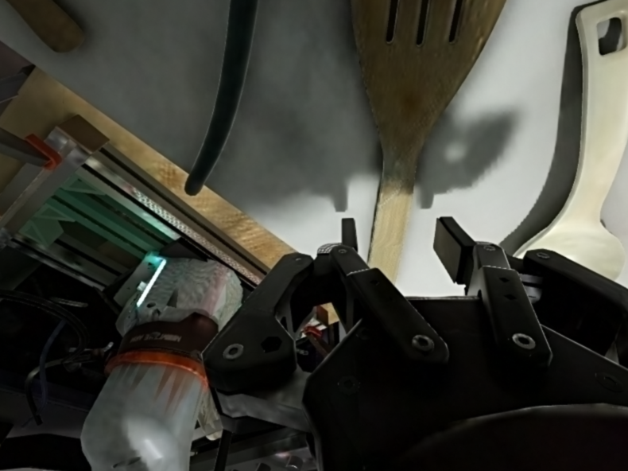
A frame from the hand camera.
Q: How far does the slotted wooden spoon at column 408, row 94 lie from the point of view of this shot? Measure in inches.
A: around 5.2 inches
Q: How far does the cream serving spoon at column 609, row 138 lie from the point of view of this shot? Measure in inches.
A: around 5.0 inches
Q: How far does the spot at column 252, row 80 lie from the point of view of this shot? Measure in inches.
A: around 5.5 inches
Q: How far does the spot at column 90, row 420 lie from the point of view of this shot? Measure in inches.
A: around 12.1 inches
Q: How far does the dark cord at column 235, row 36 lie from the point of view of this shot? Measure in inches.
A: around 3.7 inches
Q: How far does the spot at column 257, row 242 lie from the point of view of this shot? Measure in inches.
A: around 19.1 inches
